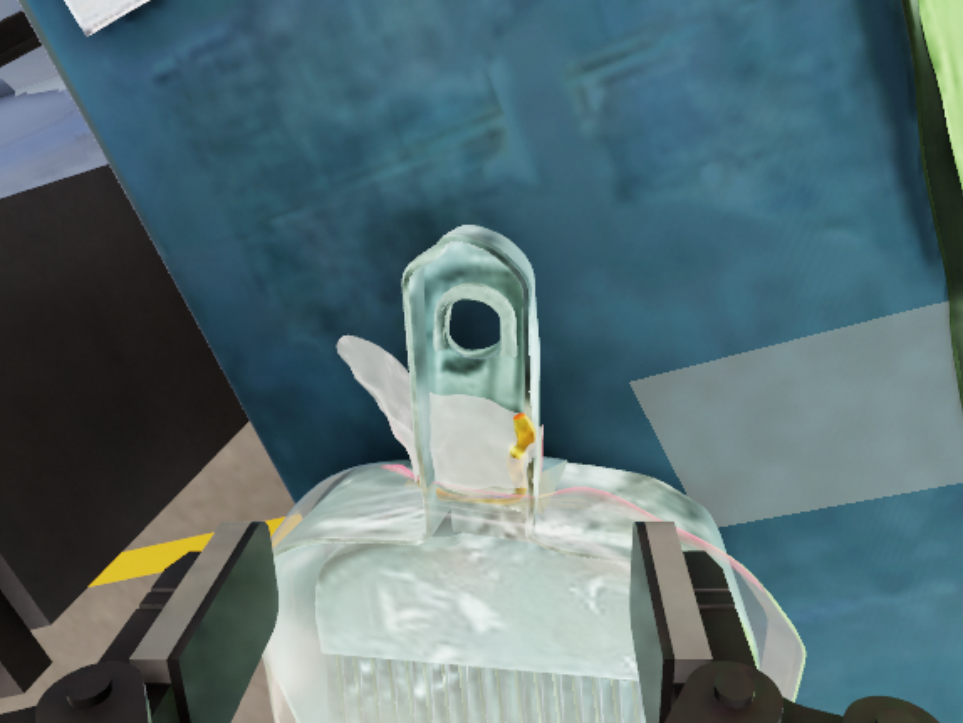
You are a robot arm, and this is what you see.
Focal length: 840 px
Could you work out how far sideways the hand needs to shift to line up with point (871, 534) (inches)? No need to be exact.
For point (871, 534): 4 inches right.

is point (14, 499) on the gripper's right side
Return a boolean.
false

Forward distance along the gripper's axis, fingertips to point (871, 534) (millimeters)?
Around 76 millimeters forward.

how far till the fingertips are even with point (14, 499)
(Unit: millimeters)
It's 134 millimeters.

